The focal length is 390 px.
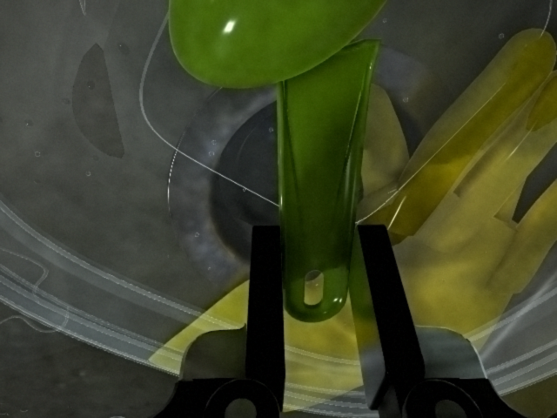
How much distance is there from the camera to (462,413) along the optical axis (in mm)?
60

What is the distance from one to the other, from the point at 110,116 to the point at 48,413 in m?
0.167

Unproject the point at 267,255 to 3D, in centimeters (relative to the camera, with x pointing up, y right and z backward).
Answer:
(-1.0, -0.2, -8.6)

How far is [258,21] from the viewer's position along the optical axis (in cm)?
6.5

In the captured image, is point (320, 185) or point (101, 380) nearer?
point (320, 185)

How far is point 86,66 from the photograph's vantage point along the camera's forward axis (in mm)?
114

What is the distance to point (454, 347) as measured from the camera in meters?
0.074

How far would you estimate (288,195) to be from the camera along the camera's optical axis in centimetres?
9.4

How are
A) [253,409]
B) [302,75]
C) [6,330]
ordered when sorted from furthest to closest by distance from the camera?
1. [6,330]
2. [302,75]
3. [253,409]

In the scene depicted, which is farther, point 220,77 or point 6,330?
point 6,330

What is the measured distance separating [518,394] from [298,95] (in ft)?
0.637

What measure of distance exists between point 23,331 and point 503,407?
17.9 centimetres

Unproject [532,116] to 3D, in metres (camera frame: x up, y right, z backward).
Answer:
(0.029, 0.080, -0.121)

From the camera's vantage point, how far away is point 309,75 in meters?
0.082

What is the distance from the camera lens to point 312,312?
4.37 inches

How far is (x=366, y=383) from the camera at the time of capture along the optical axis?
0.083m
